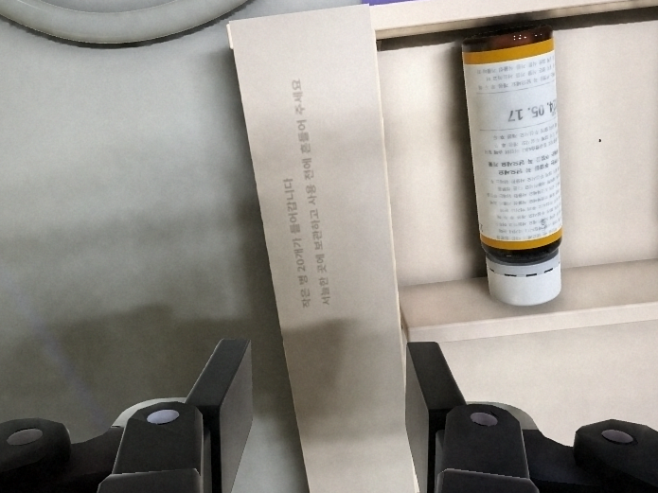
How far is the white vial seen at <508, 169> away from the spot at <387, 63>?
a: 0.086 metres b: 0.025 metres c: 0.047 metres d: 0.158 metres
-> c
Quick one: depth of the white vial seen at <508, 169>?
a: 0.049 metres b: 0.089 metres c: 0.293 metres d: 0.162 metres
-> d
What distance separates the spot at <570, 10> from the camera?
a: 0.154 metres b: 0.050 metres c: 0.029 metres d: 0.088 metres
-> a
How far into the scene is the spot at <222, 378>, counting from the camera?
a: 0.057 metres b: 0.114 metres
-> b
